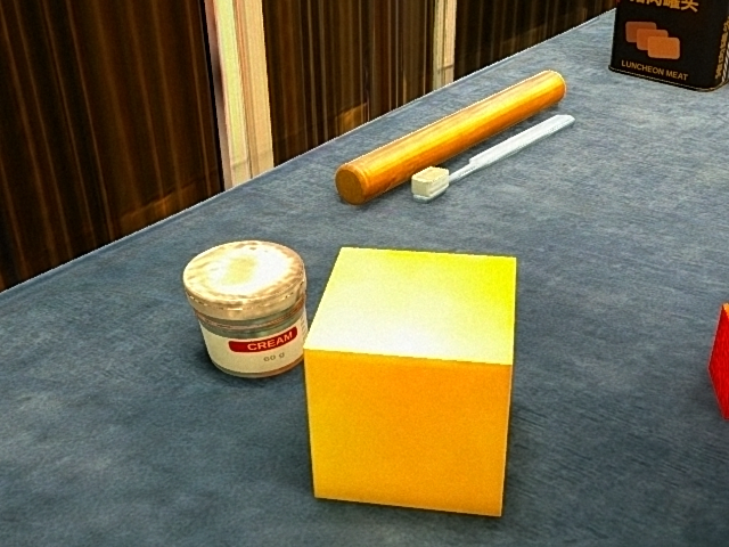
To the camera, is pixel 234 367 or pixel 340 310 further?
pixel 234 367

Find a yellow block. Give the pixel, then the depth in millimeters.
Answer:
(408, 313), 302 millimeters

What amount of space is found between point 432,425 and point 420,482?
0.090ft

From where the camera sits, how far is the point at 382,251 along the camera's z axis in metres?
0.341

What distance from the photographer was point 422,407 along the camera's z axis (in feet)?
0.957

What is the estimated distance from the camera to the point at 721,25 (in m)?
0.667

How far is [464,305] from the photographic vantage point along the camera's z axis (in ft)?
1.004

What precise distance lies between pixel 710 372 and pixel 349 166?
0.790ft

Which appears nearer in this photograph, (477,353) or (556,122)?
(477,353)

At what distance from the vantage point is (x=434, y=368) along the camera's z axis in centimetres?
28.2

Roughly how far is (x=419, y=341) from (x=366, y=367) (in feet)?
0.065

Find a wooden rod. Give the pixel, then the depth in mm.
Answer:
[526,99], 632 mm

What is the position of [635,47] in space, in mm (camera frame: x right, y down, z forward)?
(226, -189, 720)

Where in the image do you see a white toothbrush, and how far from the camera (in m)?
(436, 179), 0.528 m

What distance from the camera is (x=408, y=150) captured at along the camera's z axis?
21.52 inches

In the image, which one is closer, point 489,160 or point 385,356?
point 385,356

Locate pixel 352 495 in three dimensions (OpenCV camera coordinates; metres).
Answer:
(-0.004, 0.082, 0.318)

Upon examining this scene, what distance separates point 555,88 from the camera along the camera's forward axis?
25.84 inches

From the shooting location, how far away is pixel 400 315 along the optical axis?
302mm

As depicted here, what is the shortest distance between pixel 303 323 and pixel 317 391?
9.9 cm
